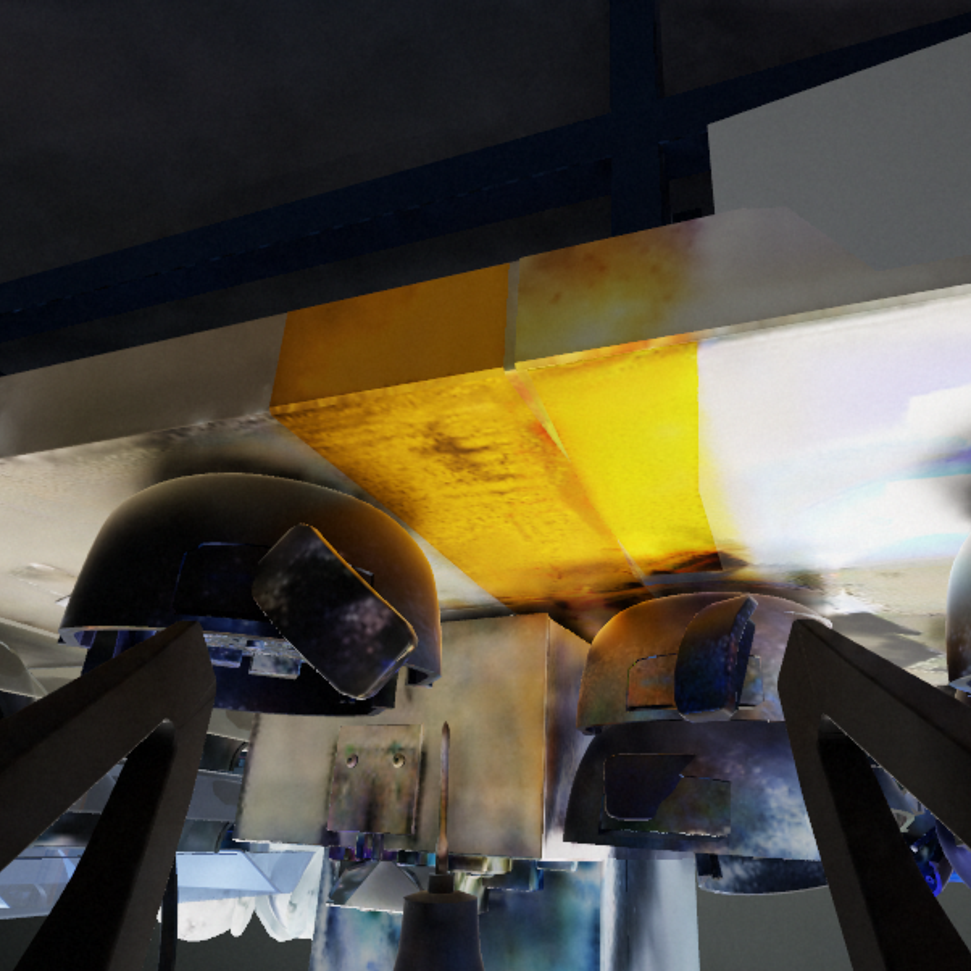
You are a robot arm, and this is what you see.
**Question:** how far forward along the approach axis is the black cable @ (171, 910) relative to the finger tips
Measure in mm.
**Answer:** Approx. 50 millimeters.

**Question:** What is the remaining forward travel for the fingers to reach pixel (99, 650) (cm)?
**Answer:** Approx. 5.6 centimeters.

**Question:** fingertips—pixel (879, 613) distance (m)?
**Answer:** Approx. 0.185 meters.

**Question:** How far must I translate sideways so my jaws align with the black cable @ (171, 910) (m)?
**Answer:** Left 0.104 meters.

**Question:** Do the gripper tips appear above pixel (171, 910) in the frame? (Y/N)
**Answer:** Y.

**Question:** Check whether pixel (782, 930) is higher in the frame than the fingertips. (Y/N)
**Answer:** N.

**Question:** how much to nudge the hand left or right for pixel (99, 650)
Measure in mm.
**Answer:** Left 100 millimeters.

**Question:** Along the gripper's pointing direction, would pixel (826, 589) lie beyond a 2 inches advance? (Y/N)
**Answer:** Y.

